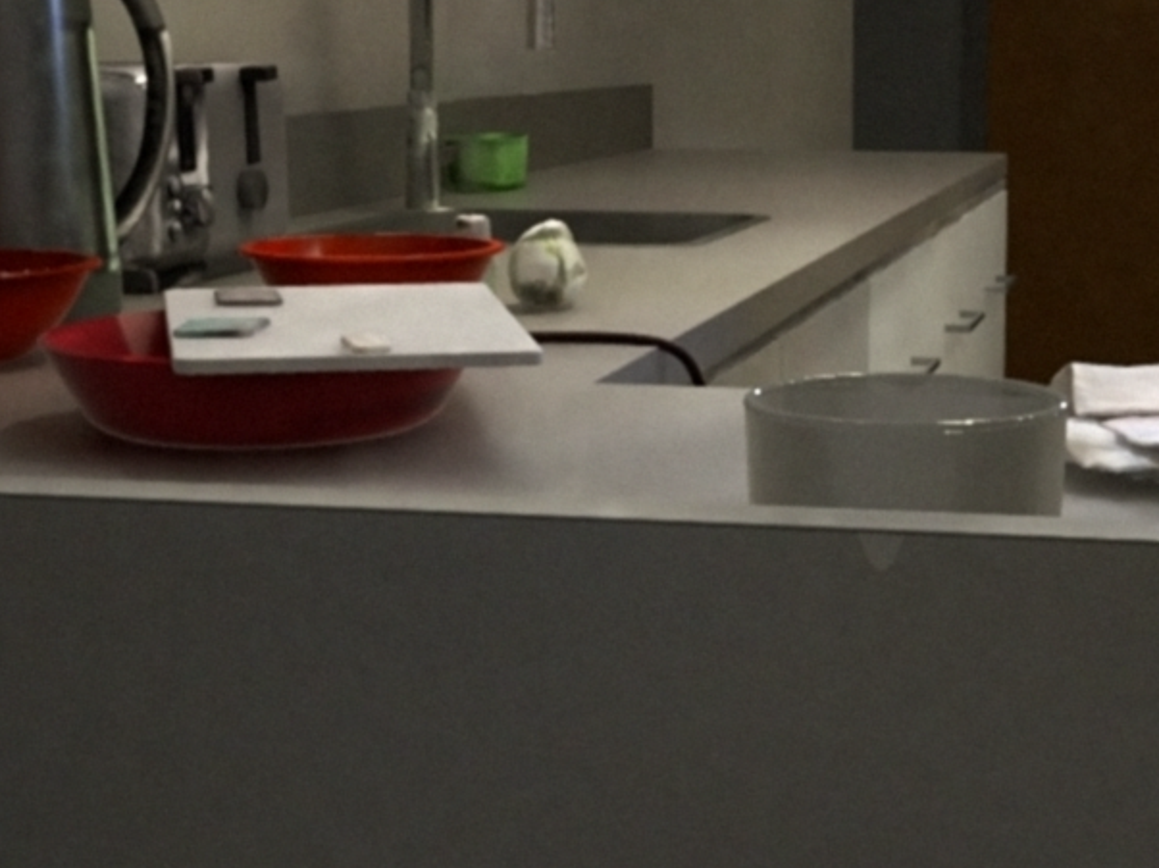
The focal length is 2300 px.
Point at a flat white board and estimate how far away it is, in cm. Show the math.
Position in the image: (276, 314)
Edge pixels: (167, 332), (519, 323)
Apparent size = sqrt((519 - 167)^2 + (332 - 323)^2) = 352 px
Real size ≈ 16.7 cm
Depth = focal length * real size / apparent size = 2300 * 16.7 / 352 = 109.1 cm
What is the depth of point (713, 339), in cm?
160.6
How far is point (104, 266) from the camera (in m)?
1.541
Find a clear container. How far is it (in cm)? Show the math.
Position in the image: (1002, 430)
Edge pixels: (745, 435), (1066, 448)
Apparent size = sqrt((1066 - 745)^2 + (448 - 435)^2) = 321 px
Real size ≈ 6.9 cm
Depth = focal length * real size / apparent size = 2300 * 6.9 / 321 = 49.4 cm
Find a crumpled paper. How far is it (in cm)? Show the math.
Position in the image: (557, 256)
Edge pixels: (528, 231), (560, 305)
Apparent size = sqrt((560 - 528)^2 + (305 - 231)^2) = 81 px
Real size ≈ 5.8 cm
Depth = focal length * real size / apparent size = 2300 * 5.8 / 81 = 164.7 cm
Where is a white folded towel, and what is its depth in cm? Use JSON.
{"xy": [1125, 434], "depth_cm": 101.8}
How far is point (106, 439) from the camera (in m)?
1.110
